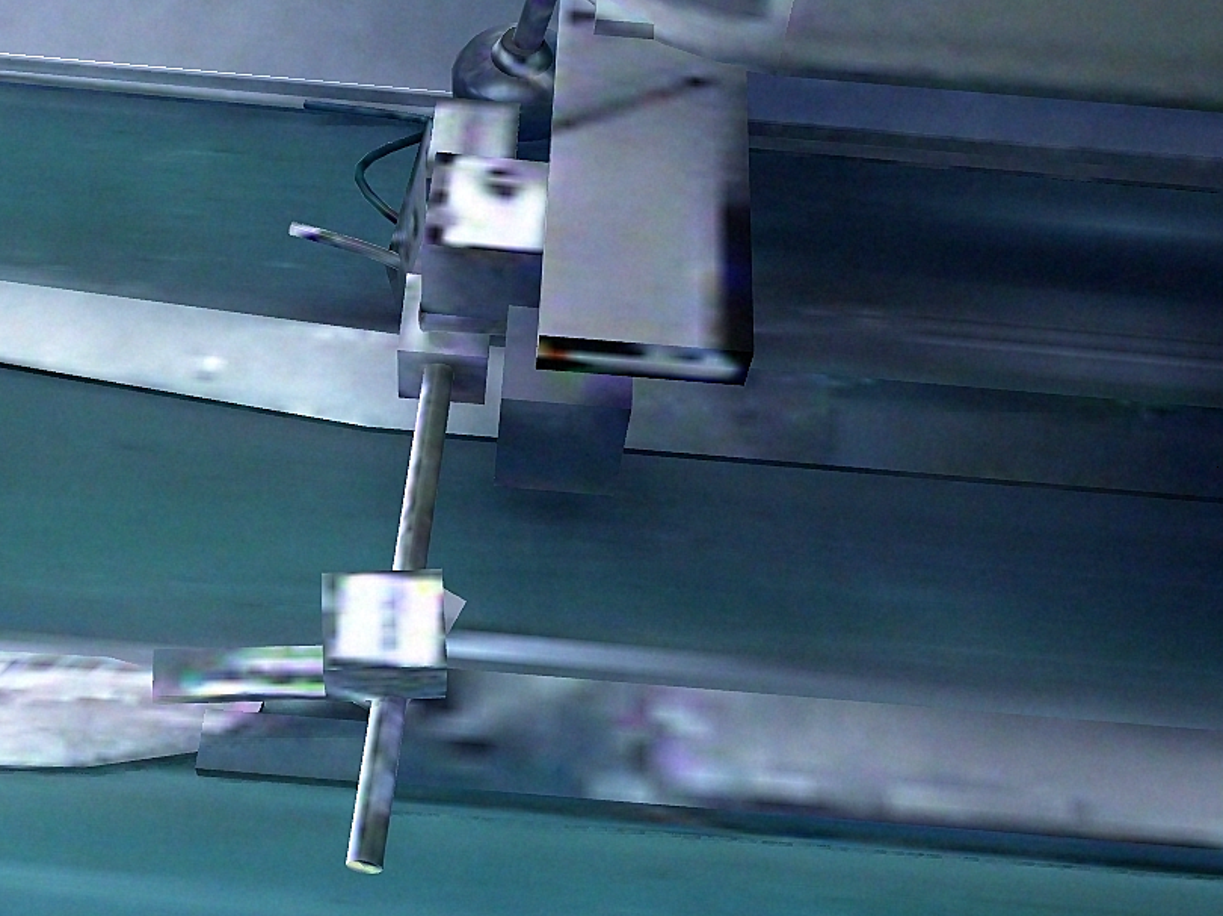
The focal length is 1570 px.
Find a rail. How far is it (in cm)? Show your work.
Pixel: (823, 752)
Endpoints: (824, 845), (836, 700)
Size in pixels = sqrt((836 - 824)^2 + (845 - 700)^2) = 145 px
Physical size ≈ 2.5 cm
Distance from the camera = focal length * physical size / size in pixels = 1570 * 2.5 / 145 = 27.1 cm
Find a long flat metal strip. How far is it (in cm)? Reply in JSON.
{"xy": [117, 335], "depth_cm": 31.9}
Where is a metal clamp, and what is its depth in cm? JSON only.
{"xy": [382, 669], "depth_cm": 21.8}
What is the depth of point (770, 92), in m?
0.36
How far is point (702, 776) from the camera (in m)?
0.26
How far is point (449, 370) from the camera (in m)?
0.26
